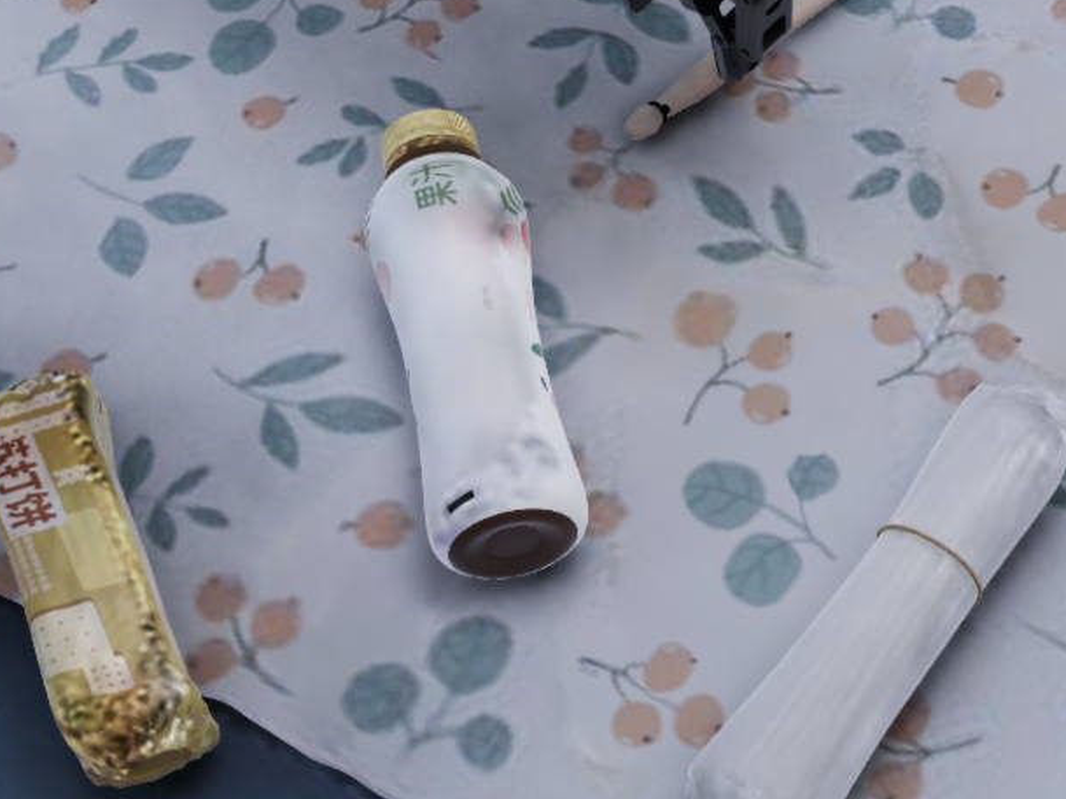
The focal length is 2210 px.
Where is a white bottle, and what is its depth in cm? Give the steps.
Position in the image: (503, 400)
Edges: (406, 370), (540, 342)
Size in the image = sqrt((540 - 406)**2 + (370 - 342)**2) = 137 px
Physical size ~ 5.7 cm
Distance from the camera = focal length * physical size / size in the image = 2210 * 5.7 / 137 = 91.9 cm
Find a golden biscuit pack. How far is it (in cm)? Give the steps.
Position in the image: (67, 568)
Edges: (23, 603), (148, 559)
Size in the image = sqrt((148 - 23)**2 + (603 - 559)**2) = 133 px
Physical size ~ 5.3 cm
Distance from the camera = focal length * physical size / size in the image = 2210 * 5.3 / 133 = 88.1 cm
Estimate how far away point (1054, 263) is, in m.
1.026
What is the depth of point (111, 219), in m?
1.025
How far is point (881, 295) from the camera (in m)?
1.012
